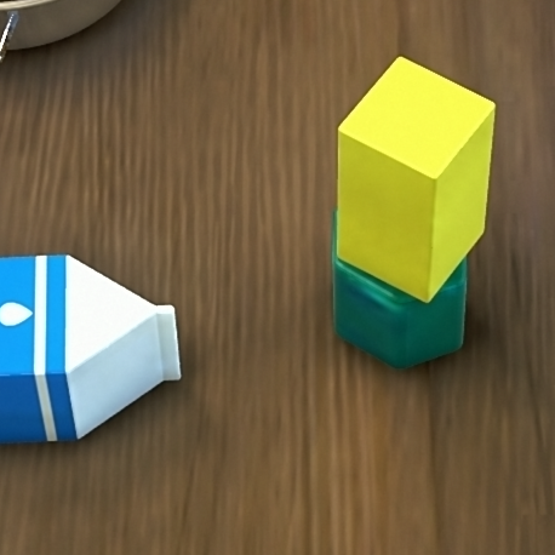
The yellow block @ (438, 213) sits 69 centimetres from the camera.
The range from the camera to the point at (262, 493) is 74 centimetres.
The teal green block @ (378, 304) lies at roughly 73 centimetres from the camera.
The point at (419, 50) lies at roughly 82 centimetres from the camera.
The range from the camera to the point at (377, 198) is 69 centimetres.
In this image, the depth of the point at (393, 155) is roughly 68 centimetres.
